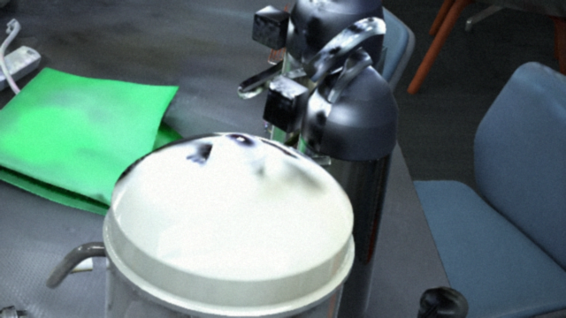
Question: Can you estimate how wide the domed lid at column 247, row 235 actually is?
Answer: Around 0.22 m

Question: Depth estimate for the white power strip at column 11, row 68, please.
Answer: Around 1.99 m

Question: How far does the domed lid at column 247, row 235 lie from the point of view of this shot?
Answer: Around 0.97 m

